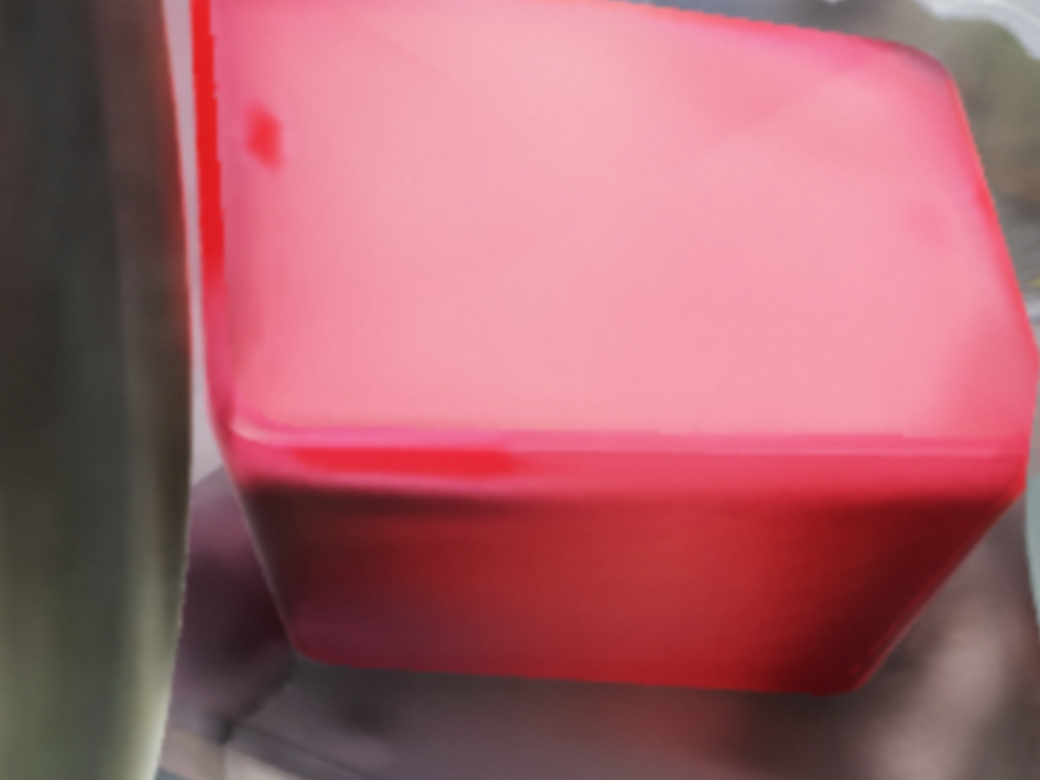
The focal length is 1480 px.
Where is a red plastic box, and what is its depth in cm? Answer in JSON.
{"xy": [709, 403], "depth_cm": 17.2}
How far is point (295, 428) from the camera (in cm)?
16.1
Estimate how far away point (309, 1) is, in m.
0.192
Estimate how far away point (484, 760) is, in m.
0.186
